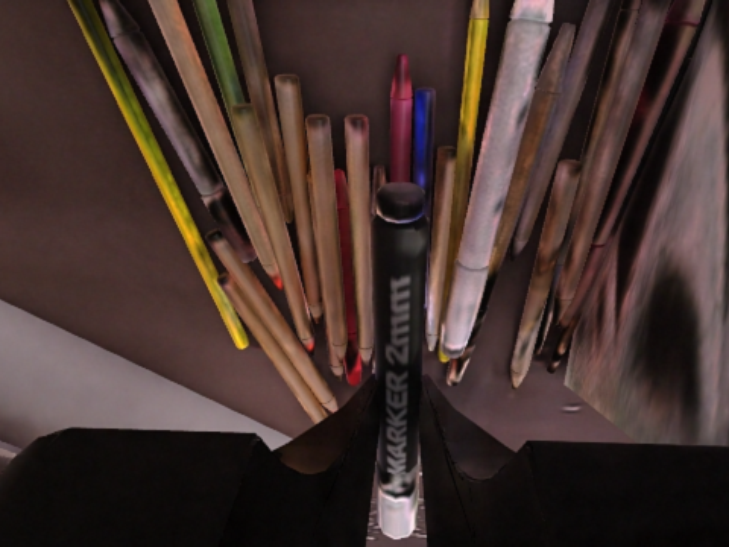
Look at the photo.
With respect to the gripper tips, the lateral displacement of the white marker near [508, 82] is 3 centimetres to the right.
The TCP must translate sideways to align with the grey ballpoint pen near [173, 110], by 8 centimetres to the left.
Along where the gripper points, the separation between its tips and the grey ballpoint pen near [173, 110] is 6 centimetres.
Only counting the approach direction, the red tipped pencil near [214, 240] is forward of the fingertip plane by 6 centimetres.
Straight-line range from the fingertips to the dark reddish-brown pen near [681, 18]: 14 centimetres.
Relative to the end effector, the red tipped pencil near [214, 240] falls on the left.
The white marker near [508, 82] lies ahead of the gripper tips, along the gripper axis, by 6 centimetres.
